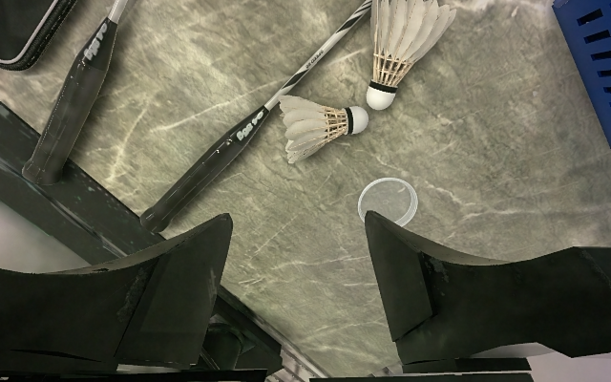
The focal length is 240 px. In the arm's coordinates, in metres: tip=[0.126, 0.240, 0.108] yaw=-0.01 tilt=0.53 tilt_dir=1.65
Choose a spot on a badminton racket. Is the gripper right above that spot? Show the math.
Badminton racket: at (97, 59)
Spot straight below the gripper: (307, 153)
Error right in the picture ≈ -0.197 m
Error up in the picture ≈ 0.099 m
Picture right, in the arm's axes = (cos(yaw), sin(yaw)) = (cos(-0.01), sin(-0.01)) = (1.000, -0.010)
Picture up, in the arm's axes = (-sin(yaw), cos(yaw)) = (0.010, 1.000)
Move = error right · picture right + error up · picture up = -0.197 · (1.000, -0.010) + 0.099 · (0.010, 1.000) = (-0.196, 0.101) m
New position = tip + move = (0.126, 0.240) + (-0.196, 0.101) = (-0.070, 0.341) m
Distance to move = √((-0.196)² + 0.101²) = 0.220 m
Lined up (within 0.02 m)? 0.220 ≥ 0.02, so no
